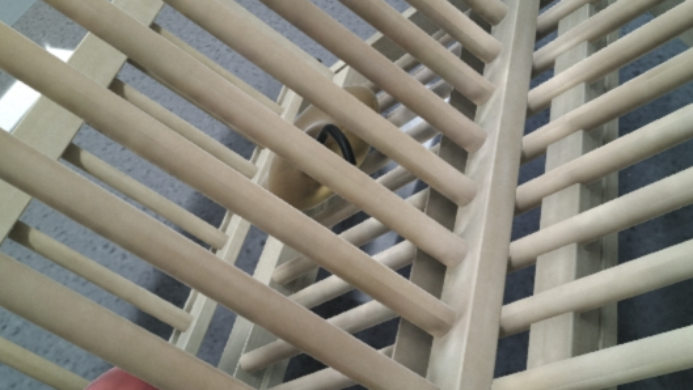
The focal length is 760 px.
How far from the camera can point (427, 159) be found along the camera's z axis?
213mm

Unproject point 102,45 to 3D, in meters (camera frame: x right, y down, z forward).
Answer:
(-0.114, -0.070, 0.353)

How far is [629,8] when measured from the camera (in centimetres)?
23.8

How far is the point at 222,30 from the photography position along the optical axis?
19.3 cm

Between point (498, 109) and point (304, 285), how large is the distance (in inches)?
5.08

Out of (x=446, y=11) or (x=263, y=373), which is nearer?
(x=446, y=11)

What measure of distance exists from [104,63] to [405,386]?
240 millimetres

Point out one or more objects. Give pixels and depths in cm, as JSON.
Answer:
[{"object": "dish rack", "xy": [491, 62], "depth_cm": 26.3}]

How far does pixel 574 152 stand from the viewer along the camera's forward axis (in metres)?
0.22

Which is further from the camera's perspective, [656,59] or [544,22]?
[656,59]

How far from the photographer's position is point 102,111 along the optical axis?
16.1cm

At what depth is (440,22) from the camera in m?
0.26

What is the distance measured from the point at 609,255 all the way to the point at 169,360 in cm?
12.0

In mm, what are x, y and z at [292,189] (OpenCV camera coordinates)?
(-21, -2, 302)

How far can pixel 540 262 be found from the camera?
7.88 inches

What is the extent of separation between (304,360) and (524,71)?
173 mm

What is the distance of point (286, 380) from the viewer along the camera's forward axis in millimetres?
348

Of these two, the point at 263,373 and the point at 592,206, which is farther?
the point at 263,373
